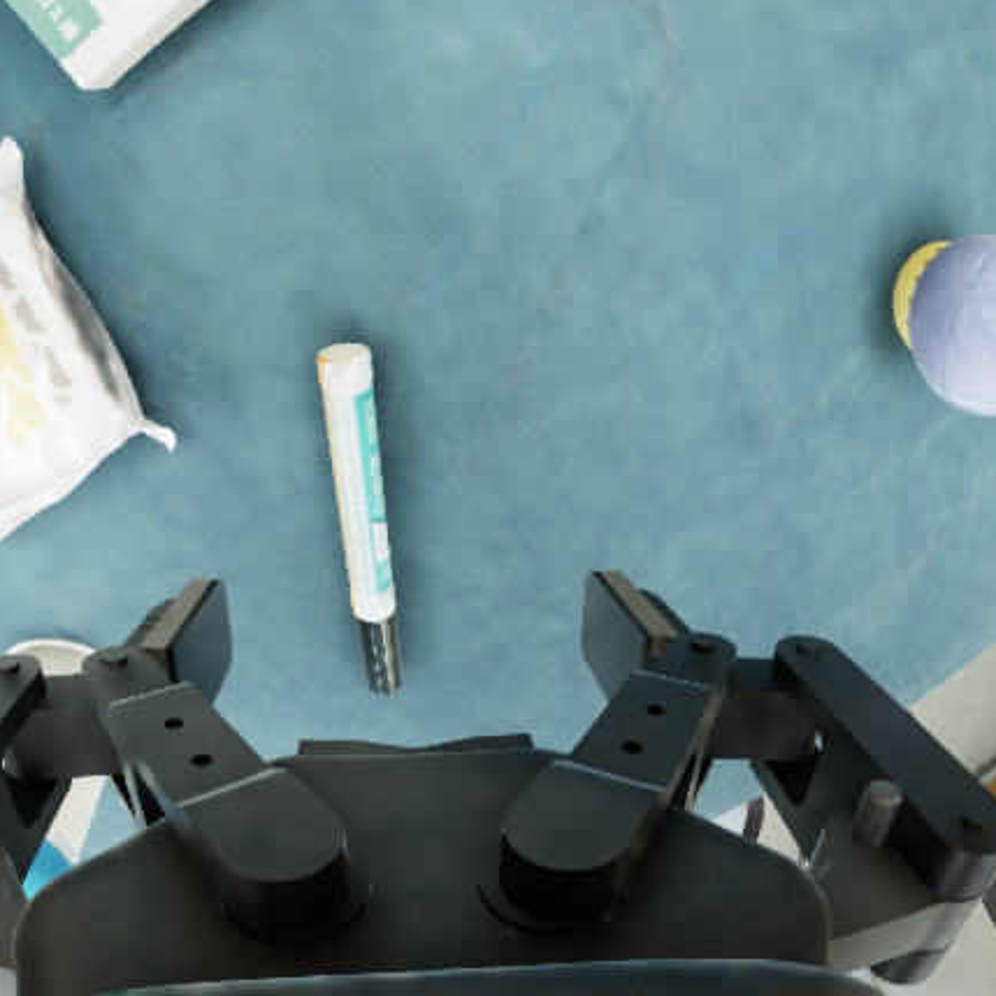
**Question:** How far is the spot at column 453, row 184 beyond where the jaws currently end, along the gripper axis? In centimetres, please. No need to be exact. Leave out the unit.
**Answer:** 5

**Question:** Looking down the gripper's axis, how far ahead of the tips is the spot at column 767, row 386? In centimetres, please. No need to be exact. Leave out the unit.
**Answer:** 7

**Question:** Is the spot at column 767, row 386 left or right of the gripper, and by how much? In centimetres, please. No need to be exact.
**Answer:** 13 right

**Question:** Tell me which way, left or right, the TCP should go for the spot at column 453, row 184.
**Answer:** right

